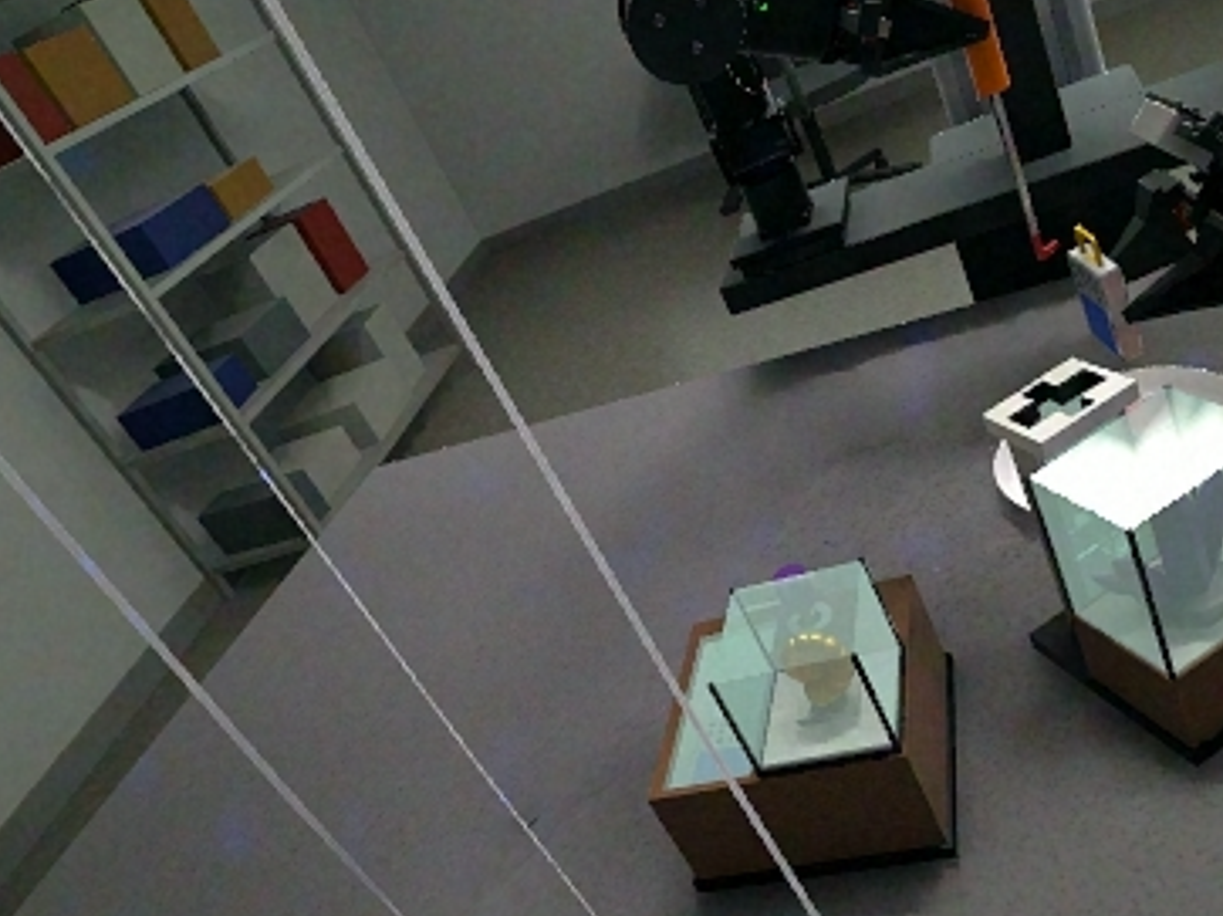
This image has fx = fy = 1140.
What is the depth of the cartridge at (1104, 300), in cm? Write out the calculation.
Actual size ≈ 9.4 cm
Edge pixels: (1084, 230), (1123, 361)
Size in pixels = √((1123 − 1084)² + (361 − 230)²) = 137 px
Distance = focal length × actual size ÷ size in pixels = 1140 × 9.4 ÷ 137 = 78.2 cm
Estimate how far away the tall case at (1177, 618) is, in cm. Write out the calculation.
Actual size ≈ 20.8 cm
Edge pixels: (1121, 375), (1210, 756)
Size in pixels = √((1210 − 1121)² + (756 − 375)²) = 391 px
Distance = focal length × actual size ÷ size in pixels = 1140 × 20.8 ÷ 391 = 60.6 cm
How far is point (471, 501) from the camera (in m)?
1.276
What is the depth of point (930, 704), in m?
0.671
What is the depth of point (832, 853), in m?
0.644
